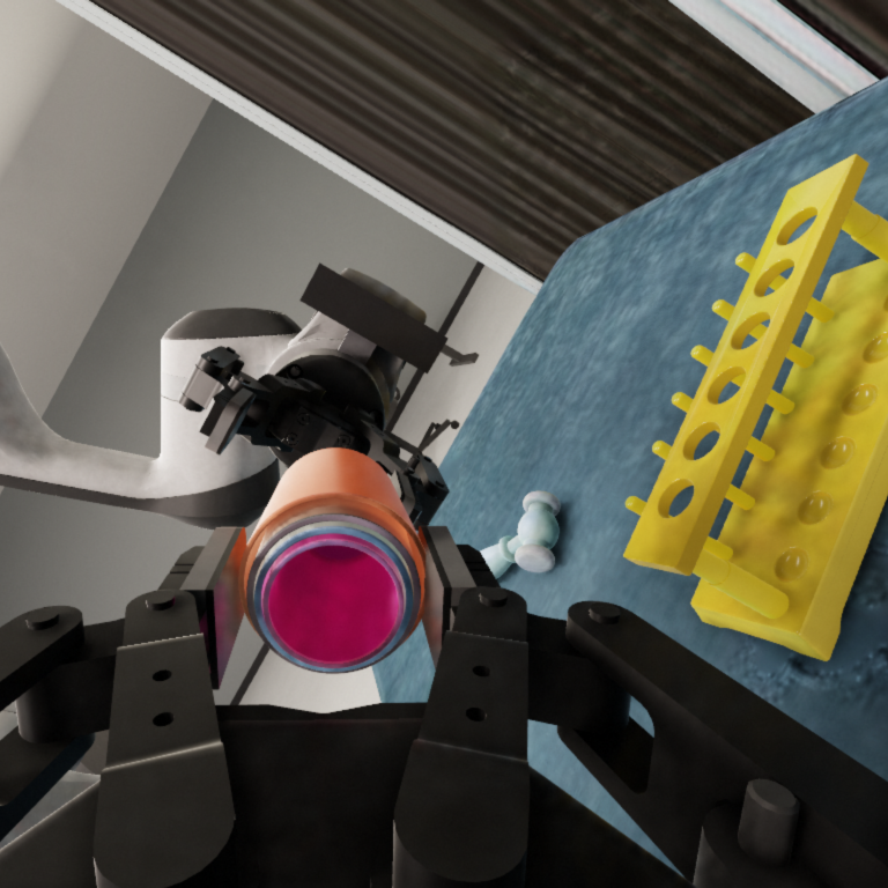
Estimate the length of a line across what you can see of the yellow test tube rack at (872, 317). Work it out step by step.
True span ≈ 23.3 cm
Edge pixels: (711, 624), (866, 209)
Span in pixels = √((866 − 711)² + (624 − 209)²) = 443 px
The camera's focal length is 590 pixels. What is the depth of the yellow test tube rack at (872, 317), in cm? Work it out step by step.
Depth = focal length × true span ÷ span in pixels = 590 × 23.3 ÷ 443 = 31.0 cm
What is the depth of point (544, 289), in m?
0.99
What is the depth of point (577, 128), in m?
0.97
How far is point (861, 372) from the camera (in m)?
0.32
